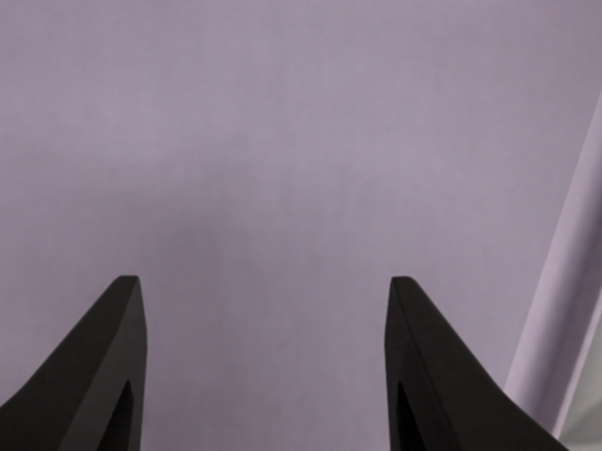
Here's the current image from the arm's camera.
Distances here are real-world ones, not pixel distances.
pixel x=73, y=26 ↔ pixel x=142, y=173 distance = 3.8 centimeters.
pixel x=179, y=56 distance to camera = 21.0 centimeters.
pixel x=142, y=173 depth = 21.5 centimeters.
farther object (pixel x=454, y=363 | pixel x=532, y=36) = Pixel x=532, y=36.
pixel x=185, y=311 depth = 22.2 centimeters.
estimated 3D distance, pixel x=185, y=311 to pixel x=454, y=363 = 12.8 centimeters.
